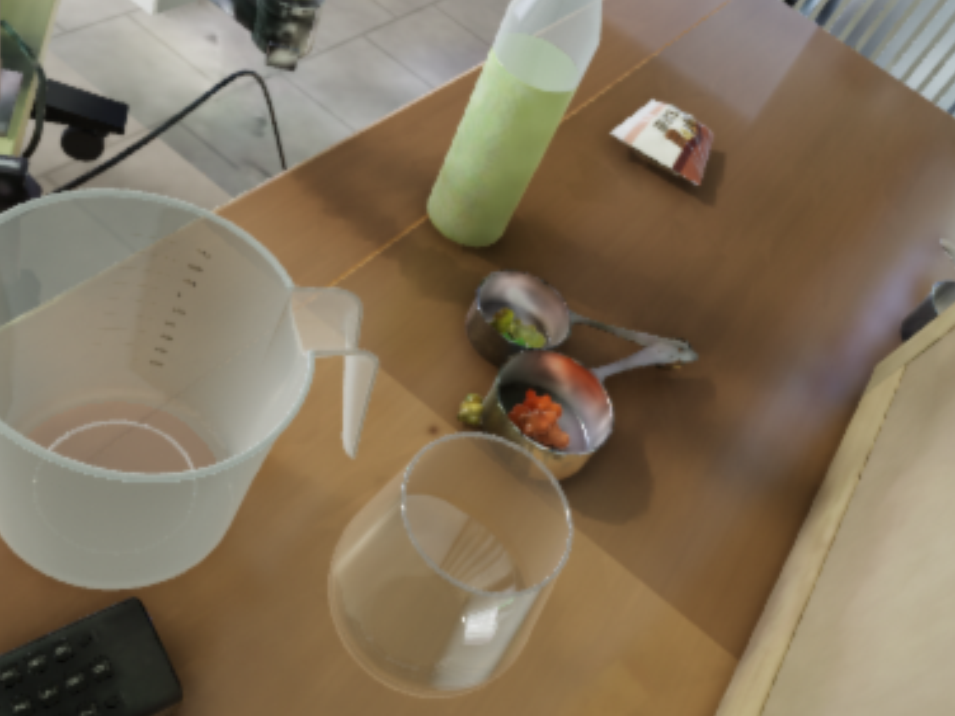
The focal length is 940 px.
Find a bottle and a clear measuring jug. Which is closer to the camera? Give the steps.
Bottle: pixel (534, 102), depth: about 53.9 cm
Clear measuring jug: pixel (77, 432), depth: about 44.1 cm
Depths: 44.1 < 53.9
Answer: clear measuring jug
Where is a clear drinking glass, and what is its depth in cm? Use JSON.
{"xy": [501, 539], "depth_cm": 44.5}
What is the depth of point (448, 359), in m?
0.556
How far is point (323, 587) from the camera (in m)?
0.437
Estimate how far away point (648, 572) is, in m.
0.509
